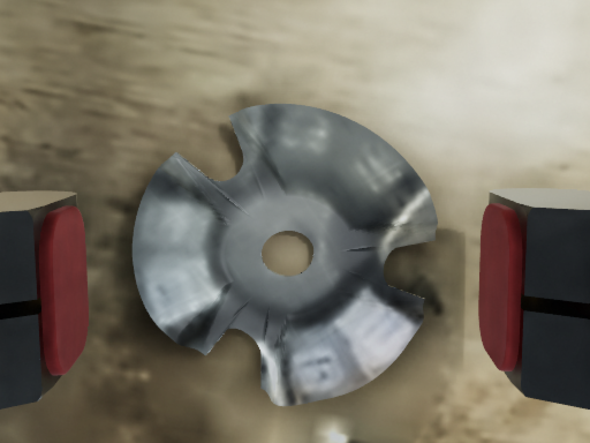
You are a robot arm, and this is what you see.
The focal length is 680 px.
From where the camera sits, does the surface at x=29, y=351 lie nearer than the shiny ramp plate @ x=350, y=308?
=> Yes.
From where the camera sits, does the surface at x=159, y=225 lie nearer than the surface at x=521, y=369?
=> No.
From where the camera sits, does the surface at x=10, y=271 lie nearer than the surface at x=168, y=321?
=> Yes.
In three-dimensional space, how far apart are the shiny ramp plate @ x=350, y=308 and the surface at x=326, y=285?
=> 1.0 centimetres.
how far away is the surface at x=326, y=285 from the camera in this shot
=> 19.8 centimetres.
Determine whether the surface at x=219, y=200 is positioned at a distance of less than 8 centimetres from the camera.
=> No.
Please compute the straight-line distance between the surface at x=29, y=351 and the surface at x=159, y=225.
=> 6.3 centimetres.
